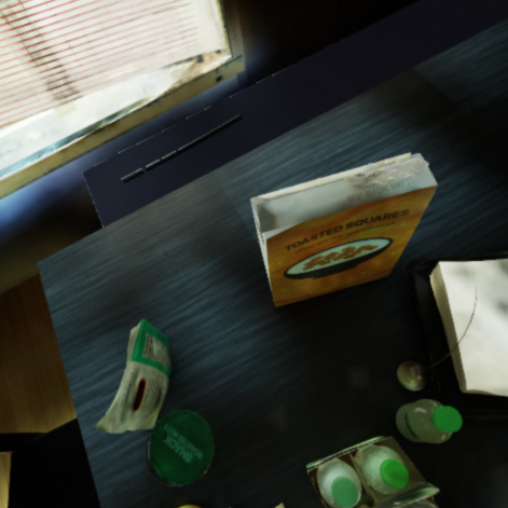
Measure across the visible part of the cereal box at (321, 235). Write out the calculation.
Real size ≈ 19.5 cm
Edge pixels: (262, 253), (426, 206)
Apparent size = √((426 - 262)² + (253 - 206)²) = 171 px
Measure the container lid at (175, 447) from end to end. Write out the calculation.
Real size ≈ 9.0 cm
Edge pixels: (150, 447), (214, 447)
Apparent size = 214 - 150 = 64 px
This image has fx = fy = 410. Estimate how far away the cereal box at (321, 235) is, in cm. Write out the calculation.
Distance from the camera = focal length · real size / apparent size = 410 · 19.5 / 171 = 46.8 cm
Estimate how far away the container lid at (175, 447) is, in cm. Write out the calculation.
Distance from the camera = focal length · real size / apparent size = 410 · 9.0 / 64 = 57.7 cm
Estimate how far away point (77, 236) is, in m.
1.617
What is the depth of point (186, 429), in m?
0.566
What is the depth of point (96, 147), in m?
1.305
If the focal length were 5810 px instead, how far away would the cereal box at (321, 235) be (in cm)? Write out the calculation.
Distance from the camera = focal length · real size / apparent size = 5810 · 19.5 / 171 = 662.5 cm
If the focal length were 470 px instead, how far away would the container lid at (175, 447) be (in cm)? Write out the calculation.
Distance from the camera = focal length · real size / apparent size = 470 · 9.0 / 64 = 66.1 cm
